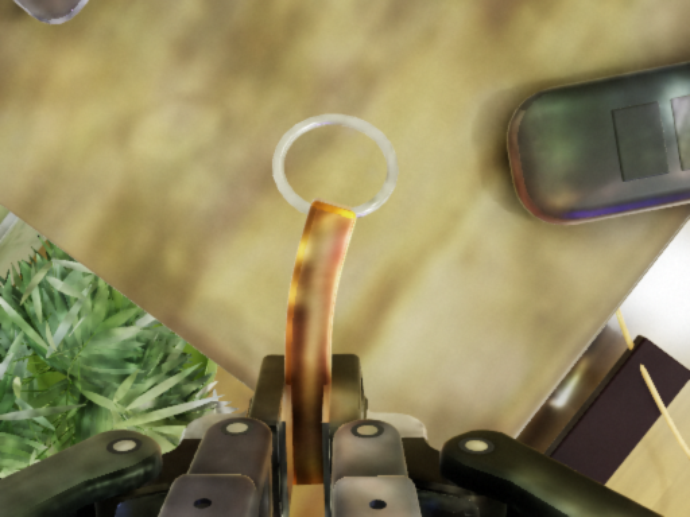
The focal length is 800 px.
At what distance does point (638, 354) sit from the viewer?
911 millimetres

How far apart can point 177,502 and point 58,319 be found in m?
0.498

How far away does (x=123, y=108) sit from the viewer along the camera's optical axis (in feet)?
0.709

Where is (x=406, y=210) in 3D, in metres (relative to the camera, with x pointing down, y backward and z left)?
(-0.013, -0.218, -0.017)

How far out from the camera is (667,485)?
3.264 ft

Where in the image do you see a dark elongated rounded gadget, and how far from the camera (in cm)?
(647,146), 20.2 cm

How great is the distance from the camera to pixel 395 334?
22.0cm

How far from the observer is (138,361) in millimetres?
588

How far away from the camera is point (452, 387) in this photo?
0.726 feet

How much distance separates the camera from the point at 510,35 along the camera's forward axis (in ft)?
0.704

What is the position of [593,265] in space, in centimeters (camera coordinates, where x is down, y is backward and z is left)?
(0.2, -21.9, -6.8)

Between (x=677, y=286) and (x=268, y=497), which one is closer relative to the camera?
(x=268, y=497)

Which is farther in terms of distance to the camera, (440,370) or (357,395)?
(440,370)

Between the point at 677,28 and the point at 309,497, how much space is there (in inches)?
34.31

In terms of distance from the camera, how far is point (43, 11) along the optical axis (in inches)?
7.43

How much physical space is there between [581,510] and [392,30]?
0.141 metres

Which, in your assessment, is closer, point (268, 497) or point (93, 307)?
point (268, 497)
